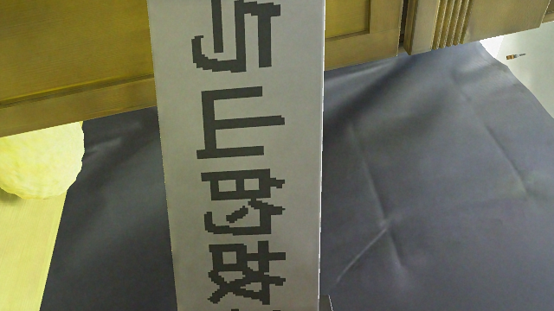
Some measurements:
depth check: the surface at (202, 24) beyond the surface at (25, 91)? (yes/no) no
depth check: the surface at (62, 84) beyond the surface at (187, 35)? (yes/no) yes
depth check: the surface at (237, 208) beyond the surface at (435, 44)? (yes/no) no
